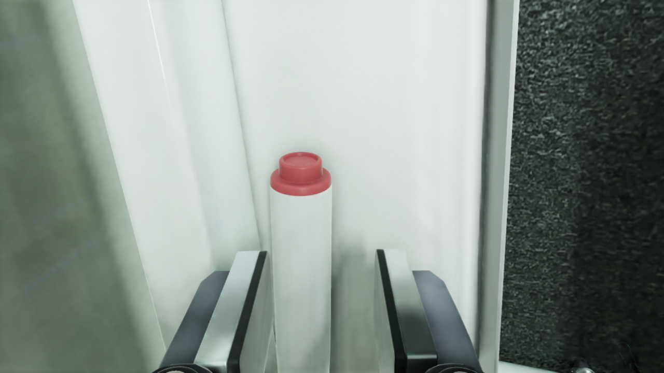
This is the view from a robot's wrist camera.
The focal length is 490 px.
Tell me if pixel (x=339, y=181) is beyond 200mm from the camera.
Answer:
no
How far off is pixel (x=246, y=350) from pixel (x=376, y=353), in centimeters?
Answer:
I get 9.0cm.
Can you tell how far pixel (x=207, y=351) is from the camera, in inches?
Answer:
The camera is 3.0in from pixel (x=207, y=351).
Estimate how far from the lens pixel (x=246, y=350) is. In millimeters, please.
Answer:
Close to 80mm.
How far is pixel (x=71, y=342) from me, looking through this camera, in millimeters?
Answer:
About 461mm from the camera.
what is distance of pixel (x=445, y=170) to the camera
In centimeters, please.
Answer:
Around 12.8cm.
